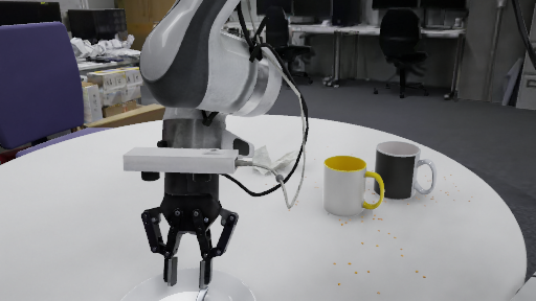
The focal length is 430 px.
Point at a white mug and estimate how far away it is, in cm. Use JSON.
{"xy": [340, 171], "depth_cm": 78.4}
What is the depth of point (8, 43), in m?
1.717
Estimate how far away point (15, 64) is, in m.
1.737
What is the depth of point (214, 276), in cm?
62.9
